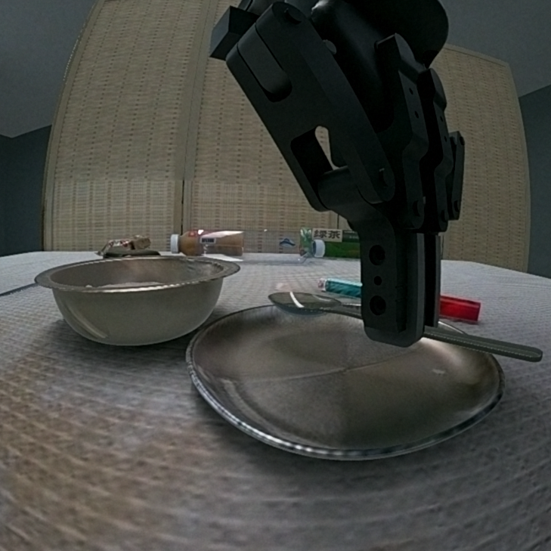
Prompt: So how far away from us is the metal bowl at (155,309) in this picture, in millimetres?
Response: Along the camera's viewing axis, the metal bowl at (155,309) is 119 mm out.

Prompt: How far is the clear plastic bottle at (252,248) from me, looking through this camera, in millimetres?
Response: The clear plastic bottle at (252,248) lies at roughly 461 mm from the camera.

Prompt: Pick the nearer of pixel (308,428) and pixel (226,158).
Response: Of pixel (308,428) and pixel (226,158), the camera is closer to pixel (308,428).

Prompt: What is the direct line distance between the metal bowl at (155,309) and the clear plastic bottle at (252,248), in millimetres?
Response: A string stretched from the metal bowl at (155,309) to the clear plastic bottle at (252,248) would measure 348 mm.

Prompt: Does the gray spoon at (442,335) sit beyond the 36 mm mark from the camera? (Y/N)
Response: Y

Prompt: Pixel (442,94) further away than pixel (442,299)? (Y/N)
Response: N

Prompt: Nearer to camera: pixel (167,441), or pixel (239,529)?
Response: Out of pixel (167,441) and pixel (239,529), closest to the camera is pixel (239,529).

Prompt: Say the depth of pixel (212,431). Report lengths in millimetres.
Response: In camera coordinates, pixel (212,431) has a depth of 76 mm.

